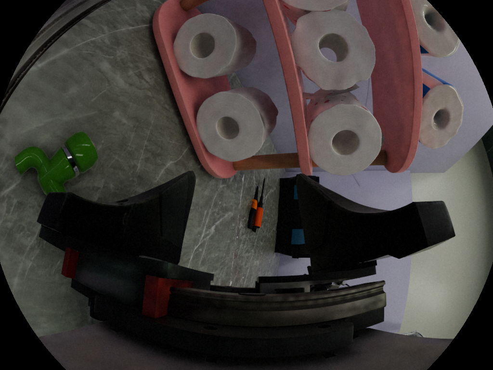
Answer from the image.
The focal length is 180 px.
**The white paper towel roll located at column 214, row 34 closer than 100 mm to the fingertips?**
No

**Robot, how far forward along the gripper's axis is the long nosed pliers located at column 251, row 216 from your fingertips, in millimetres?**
107

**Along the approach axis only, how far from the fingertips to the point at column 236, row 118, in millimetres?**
116

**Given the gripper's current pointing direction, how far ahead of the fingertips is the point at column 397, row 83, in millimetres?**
125

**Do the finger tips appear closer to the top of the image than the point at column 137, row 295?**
Yes

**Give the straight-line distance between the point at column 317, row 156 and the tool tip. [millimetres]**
140

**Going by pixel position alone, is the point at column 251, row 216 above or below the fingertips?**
Below

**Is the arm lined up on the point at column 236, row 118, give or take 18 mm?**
No

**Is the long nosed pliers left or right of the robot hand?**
right

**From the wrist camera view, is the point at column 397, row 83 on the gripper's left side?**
No

